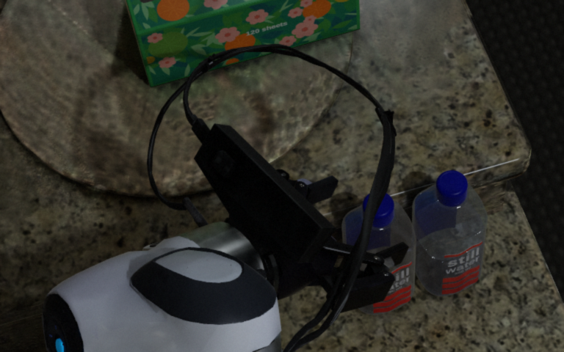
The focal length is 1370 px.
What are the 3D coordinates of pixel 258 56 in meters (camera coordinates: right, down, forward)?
(-0.024, -0.124, 1.415)

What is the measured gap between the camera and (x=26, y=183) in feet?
4.484

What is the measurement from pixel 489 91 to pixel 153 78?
1.121 ft

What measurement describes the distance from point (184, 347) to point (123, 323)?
5.2 cm

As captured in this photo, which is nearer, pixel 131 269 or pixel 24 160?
pixel 131 269

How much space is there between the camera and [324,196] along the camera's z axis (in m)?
1.254

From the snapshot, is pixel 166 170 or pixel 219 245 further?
pixel 166 170

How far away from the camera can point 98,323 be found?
3.218 feet

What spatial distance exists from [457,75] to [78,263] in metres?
0.427

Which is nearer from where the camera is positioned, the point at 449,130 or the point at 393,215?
the point at 393,215

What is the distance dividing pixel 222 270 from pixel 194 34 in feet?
1.404

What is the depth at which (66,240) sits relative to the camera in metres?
1.331

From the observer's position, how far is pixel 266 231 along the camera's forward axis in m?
1.072

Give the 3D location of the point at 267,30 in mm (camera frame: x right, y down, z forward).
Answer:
(-14, -147, 1383)

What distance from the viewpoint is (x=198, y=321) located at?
947mm

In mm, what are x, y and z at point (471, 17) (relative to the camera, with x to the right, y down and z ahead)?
(198, -166, 1434)

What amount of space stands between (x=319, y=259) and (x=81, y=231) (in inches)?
11.33

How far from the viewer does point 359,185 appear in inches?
52.72

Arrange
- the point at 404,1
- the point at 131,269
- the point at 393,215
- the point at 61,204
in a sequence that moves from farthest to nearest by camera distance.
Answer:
the point at 404,1 → the point at 61,204 → the point at 393,215 → the point at 131,269

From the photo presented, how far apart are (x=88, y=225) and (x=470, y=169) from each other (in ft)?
1.239

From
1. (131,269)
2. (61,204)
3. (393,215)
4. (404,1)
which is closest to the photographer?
(131,269)

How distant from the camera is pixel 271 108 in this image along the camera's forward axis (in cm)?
138.5

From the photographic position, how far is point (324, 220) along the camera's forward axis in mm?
1062
